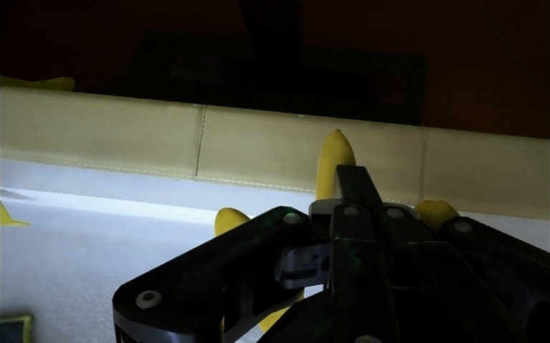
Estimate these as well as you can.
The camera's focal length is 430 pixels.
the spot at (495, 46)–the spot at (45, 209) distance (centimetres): 120
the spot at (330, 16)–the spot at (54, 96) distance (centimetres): 106
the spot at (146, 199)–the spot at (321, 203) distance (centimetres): 22
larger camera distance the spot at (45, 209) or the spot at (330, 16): spot at (330, 16)
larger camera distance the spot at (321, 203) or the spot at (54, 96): spot at (54, 96)
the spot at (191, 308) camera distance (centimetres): 9
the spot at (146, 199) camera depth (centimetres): 33
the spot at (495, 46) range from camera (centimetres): 120
